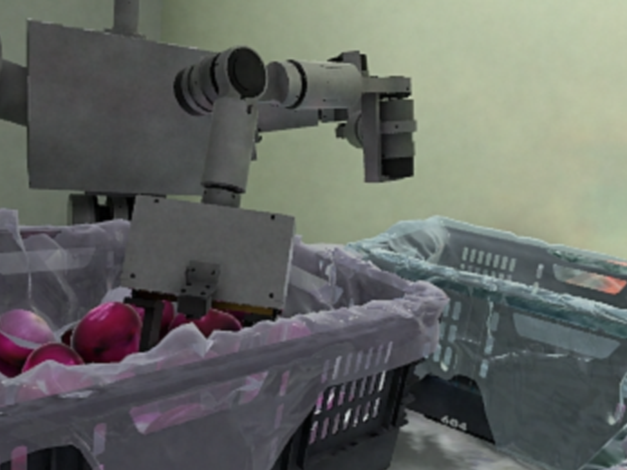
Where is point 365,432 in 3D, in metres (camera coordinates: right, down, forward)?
(0.056, 0.211, 0.584)

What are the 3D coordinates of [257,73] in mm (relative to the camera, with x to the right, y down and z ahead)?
(-53, -153, 536)

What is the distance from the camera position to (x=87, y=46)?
0.840 meters

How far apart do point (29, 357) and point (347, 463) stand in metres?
0.362

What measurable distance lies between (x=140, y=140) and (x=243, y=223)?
50.3 centimetres

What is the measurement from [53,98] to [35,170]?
11.4 centimetres

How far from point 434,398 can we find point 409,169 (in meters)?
0.317

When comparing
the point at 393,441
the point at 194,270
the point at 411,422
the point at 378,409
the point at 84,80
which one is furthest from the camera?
the point at 84,80

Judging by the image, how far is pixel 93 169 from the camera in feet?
2.952

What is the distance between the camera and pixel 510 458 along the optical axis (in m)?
0.696

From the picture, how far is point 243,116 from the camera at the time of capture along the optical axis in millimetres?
510

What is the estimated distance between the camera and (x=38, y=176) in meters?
0.868

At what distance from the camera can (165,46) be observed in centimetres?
88.8

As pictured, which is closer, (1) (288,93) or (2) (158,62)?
(1) (288,93)

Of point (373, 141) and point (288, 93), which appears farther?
point (373, 141)

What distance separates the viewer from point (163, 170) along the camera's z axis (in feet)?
3.122

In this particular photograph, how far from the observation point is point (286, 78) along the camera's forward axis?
599 mm
